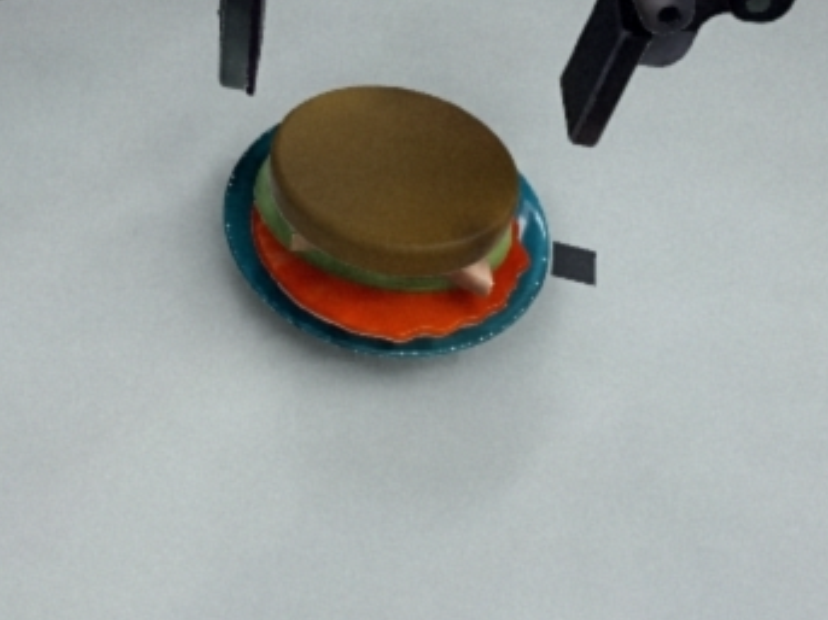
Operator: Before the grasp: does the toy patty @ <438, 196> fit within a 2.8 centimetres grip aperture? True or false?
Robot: False
